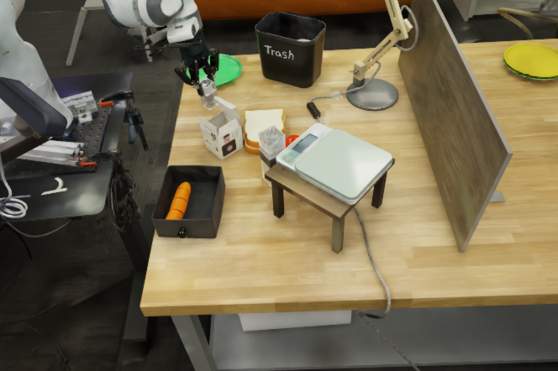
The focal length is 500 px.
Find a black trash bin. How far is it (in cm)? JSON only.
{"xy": [303, 70], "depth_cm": 142.7}
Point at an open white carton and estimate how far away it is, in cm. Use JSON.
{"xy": [228, 128], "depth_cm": 124.2}
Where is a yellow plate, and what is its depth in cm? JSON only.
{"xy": [525, 54], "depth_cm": 150.3}
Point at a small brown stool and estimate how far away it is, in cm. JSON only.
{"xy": [318, 195], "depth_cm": 99.3}
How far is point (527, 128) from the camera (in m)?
1.308
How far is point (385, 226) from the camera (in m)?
1.110
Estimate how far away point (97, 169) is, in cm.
129.0
